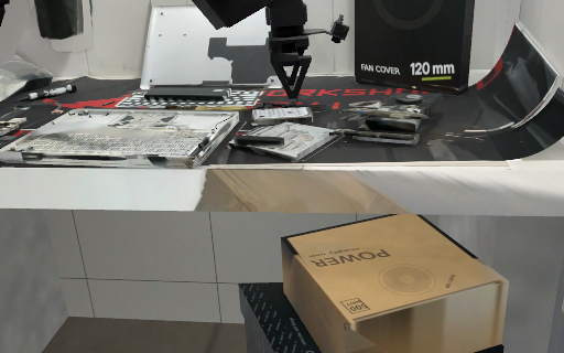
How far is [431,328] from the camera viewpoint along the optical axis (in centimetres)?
77.3

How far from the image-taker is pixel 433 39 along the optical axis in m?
1.12

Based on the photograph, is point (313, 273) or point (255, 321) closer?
point (313, 273)

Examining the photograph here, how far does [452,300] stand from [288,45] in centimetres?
53.4

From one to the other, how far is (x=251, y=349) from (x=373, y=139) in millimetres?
430

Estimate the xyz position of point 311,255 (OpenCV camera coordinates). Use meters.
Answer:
(0.045, 0.121, 0.881)

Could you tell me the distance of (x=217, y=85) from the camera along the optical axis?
127.9cm

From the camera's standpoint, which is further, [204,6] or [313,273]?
[313,273]

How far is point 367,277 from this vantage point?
818 mm

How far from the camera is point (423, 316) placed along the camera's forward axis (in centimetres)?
76.0

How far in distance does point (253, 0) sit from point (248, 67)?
1.983ft

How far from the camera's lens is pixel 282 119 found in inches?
40.03

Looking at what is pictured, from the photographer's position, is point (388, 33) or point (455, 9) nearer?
point (455, 9)

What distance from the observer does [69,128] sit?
101.0cm

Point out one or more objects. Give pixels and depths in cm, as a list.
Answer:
- silver hard drive [260,116]: 103.6 cm
- silver laptop chassis [128,142]: 92.3 cm
- clear plastic bag [12,78]: 131.0 cm

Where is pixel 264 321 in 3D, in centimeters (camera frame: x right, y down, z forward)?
(-2.7, 22.9, 91.0)

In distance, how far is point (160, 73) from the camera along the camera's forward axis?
1315 millimetres

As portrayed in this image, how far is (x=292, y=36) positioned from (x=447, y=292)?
0.48 m
